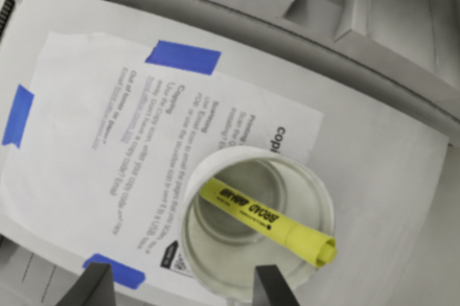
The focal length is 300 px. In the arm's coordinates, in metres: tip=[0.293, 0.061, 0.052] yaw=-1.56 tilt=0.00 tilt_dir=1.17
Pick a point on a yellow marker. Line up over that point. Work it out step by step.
Yellow marker: pixel (269, 226)
Going straight down, the gripper lands at: (191, 210)
Gap right in the image ≈ 0.047 m
Gap up in the image ≈ -0.003 m
Image right, in the arm's axes = (cos(yaw), sin(yaw)) = (cos(-1.56), sin(-1.56)) = (0.011, -1.000)
Image up, in the arm's axes = (-sin(yaw), cos(yaw)) = (1.000, 0.011)
Move = gap right × image right + gap up × image up = 0.047 × (0.011, -1.000) + (-0.003) × (1.000, 0.011) = (-0.002, -0.047) m
Goal = tip + move = (0.293, 0.061) + (-0.002, -0.047) = (0.291, 0.014) m
Distance to move = √((-0.002)² + (-0.047)²) = 0.047 m
Lined up before moving (within 0.02 m)? 0.047 ≥ 0.02, so no
